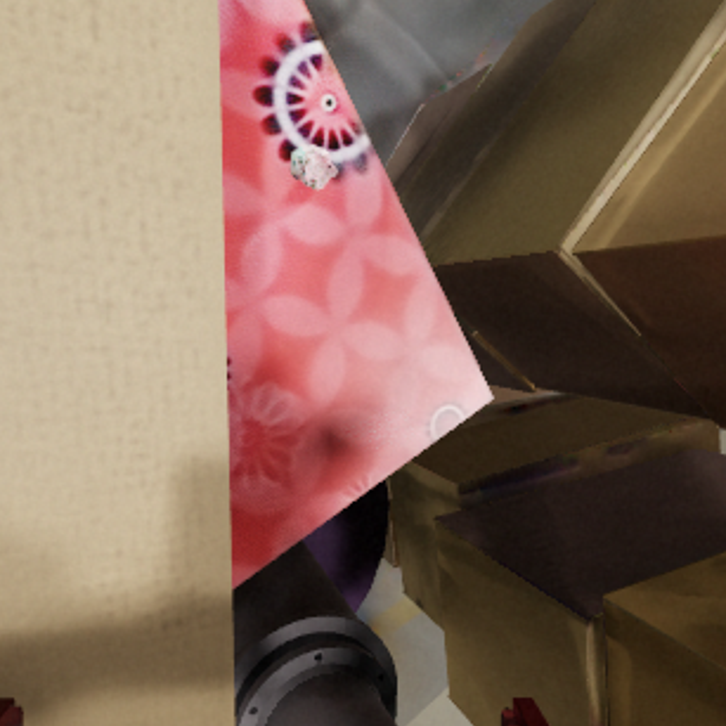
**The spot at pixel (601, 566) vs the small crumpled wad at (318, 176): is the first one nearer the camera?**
No.

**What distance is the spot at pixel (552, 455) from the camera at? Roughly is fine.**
~0.87 meters.

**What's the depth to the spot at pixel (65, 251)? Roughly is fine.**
~0.12 meters.

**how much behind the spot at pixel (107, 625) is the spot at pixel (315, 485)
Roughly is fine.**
~0.31 meters.

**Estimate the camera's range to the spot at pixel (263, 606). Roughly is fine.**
~0.50 meters.

